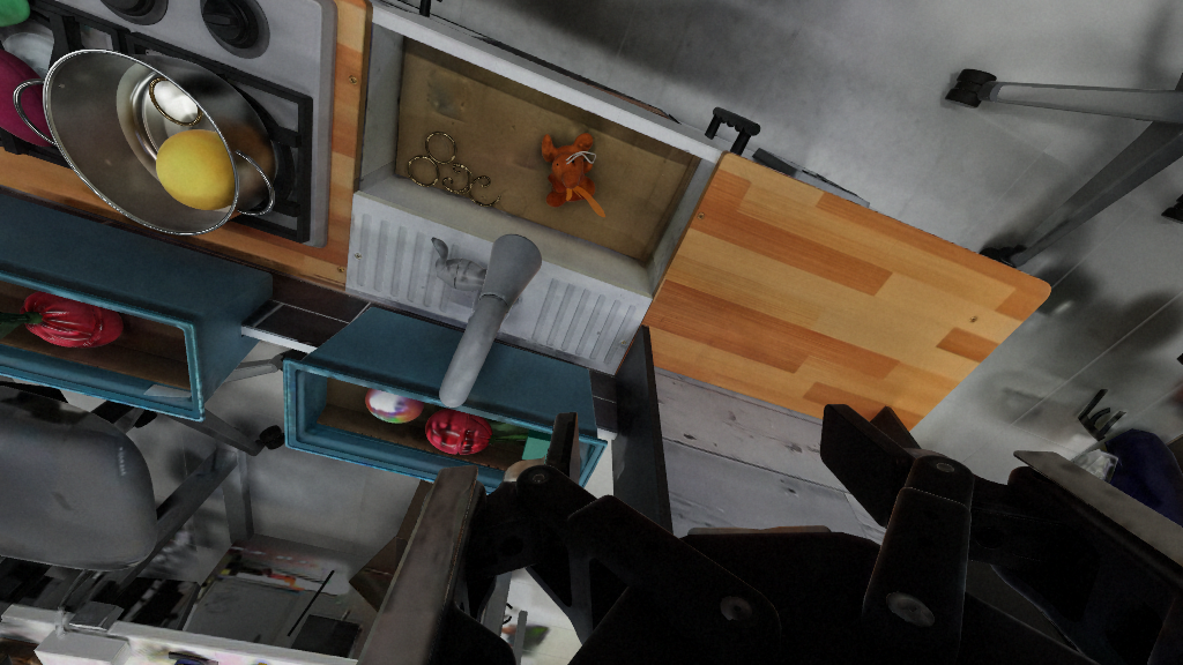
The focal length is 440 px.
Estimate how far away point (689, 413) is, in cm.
48.1
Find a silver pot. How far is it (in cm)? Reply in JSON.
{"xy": [84, 91], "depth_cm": 32.6}
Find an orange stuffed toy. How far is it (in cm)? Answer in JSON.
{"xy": [566, 166], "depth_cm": 46.4}
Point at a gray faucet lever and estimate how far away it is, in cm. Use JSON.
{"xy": [454, 270], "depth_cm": 42.7}
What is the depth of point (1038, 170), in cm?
94.2
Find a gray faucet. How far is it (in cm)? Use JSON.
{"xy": [510, 249], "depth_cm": 30.3}
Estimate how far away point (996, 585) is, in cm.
38.9
